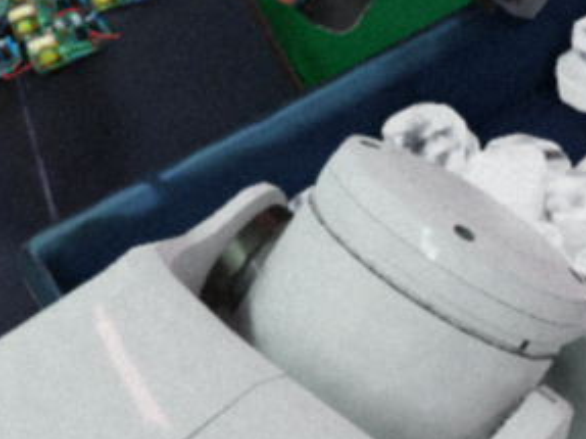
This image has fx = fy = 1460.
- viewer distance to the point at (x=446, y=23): 79.1 cm
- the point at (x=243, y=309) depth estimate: 38.0 cm
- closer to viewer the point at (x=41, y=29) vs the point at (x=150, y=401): the point at (x=150, y=401)
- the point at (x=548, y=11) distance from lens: 81.3 cm
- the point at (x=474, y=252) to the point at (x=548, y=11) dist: 49.8 cm
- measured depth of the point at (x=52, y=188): 92.3 cm
